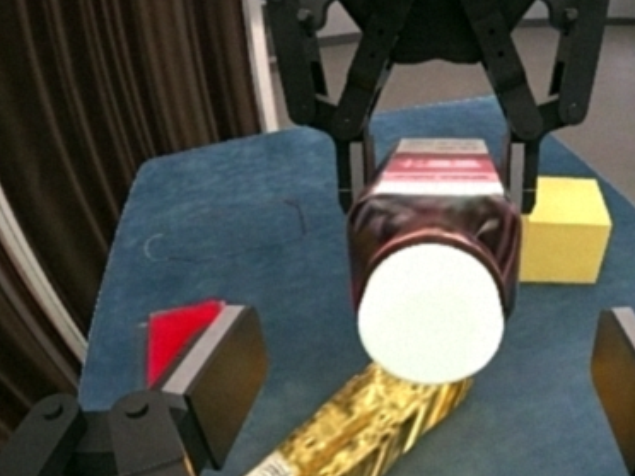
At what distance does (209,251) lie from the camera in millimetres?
487

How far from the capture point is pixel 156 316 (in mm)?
403

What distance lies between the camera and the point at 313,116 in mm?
183

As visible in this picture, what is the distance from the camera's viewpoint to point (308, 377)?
0.349 m

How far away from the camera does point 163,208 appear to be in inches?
22.27

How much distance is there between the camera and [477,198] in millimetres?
134

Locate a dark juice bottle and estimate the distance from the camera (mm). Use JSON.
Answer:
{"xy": [388, 212], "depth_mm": 136}

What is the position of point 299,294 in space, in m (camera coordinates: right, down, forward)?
(-0.017, 0.050, 0.419)

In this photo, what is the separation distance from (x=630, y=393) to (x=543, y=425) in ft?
0.791

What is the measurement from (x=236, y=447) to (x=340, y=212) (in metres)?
0.276

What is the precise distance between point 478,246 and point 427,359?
0.033 metres

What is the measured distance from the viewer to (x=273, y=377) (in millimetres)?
354

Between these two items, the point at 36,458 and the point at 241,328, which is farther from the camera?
the point at 241,328

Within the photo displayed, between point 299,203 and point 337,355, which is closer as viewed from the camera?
point 337,355

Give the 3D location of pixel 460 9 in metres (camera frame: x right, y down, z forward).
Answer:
(0.050, -0.086, 0.154)

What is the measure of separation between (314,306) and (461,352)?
0.970 ft

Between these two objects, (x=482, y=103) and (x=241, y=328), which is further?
(x=482, y=103)

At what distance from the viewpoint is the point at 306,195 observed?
54.1cm
